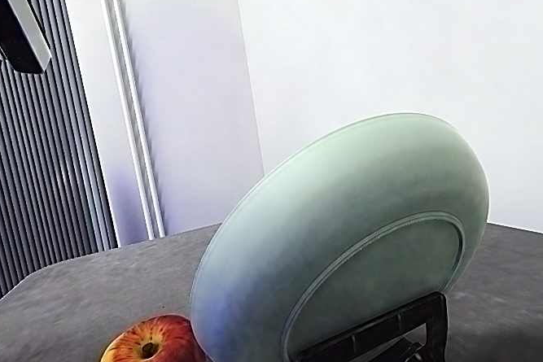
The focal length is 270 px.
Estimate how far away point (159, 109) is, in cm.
126.1
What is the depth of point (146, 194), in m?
1.26
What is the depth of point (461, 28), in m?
0.45
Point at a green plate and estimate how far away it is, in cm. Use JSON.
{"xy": [298, 276], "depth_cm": 11.0}
